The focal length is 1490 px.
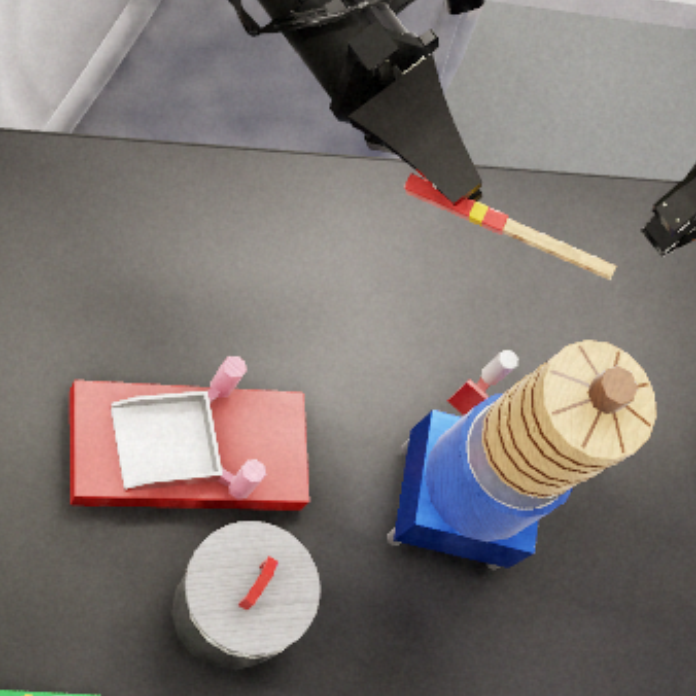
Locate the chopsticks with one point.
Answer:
(515,229)

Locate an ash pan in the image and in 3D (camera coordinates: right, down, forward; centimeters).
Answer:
(155, 456), at (-12.6, 7.2, 100.2)

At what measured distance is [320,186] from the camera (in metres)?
1.142

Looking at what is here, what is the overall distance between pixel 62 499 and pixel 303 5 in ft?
1.178

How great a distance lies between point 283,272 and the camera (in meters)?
1.107

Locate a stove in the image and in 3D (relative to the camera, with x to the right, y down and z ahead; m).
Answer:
(437, 493), at (0.060, 0.097, 0.991)

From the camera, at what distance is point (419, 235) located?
115.2 centimetres

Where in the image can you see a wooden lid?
(587,416)

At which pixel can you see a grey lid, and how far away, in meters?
(262, 569), 0.924 meters

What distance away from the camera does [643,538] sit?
111.6cm

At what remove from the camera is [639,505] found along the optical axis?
112.5cm

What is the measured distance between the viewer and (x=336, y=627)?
1021 mm

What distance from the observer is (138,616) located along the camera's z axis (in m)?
0.986

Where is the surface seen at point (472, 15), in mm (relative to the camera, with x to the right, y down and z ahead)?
(123, -323, 1486)

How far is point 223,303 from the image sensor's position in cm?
108.4

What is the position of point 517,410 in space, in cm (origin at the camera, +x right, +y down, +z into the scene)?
(10.1, 3.7, 88.0)
